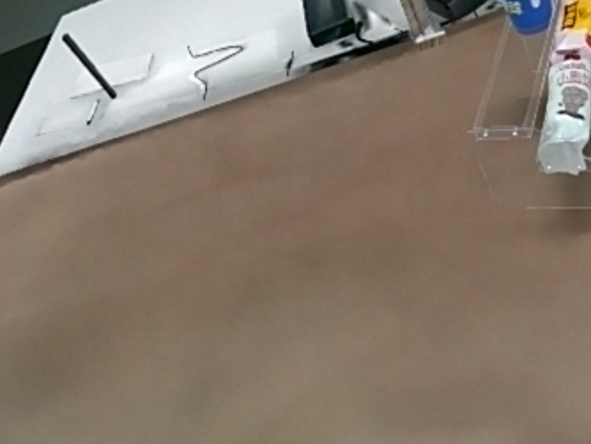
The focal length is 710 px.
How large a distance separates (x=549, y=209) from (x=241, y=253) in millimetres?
542

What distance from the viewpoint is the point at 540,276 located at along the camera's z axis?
99.7cm

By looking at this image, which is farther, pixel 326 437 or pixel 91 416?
pixel 91 416

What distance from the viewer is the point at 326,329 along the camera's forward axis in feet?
3.640

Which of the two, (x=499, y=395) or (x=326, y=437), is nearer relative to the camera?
(x=499, y=395)

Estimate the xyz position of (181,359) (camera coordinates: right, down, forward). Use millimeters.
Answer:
(-188, 228, 1206)

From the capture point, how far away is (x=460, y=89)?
4.305ft

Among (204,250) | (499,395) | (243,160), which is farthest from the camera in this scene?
(243,160)

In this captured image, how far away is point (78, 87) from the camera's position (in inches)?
78.21

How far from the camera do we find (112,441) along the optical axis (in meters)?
1.164

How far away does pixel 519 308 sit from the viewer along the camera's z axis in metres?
0.982

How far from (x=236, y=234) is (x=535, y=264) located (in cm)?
56.0

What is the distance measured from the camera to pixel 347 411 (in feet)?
3.300

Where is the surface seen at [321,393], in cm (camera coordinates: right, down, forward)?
(3.8, 24.8, 104.3)

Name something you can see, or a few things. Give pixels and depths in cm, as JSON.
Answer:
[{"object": "power supply", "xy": [328, 23], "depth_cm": 158.8}, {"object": "white snack bag", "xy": [563, 84], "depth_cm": 96.0}]

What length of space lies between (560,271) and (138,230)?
84.7 cm

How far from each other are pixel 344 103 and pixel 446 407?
2.308 feet

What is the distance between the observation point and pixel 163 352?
1.234m
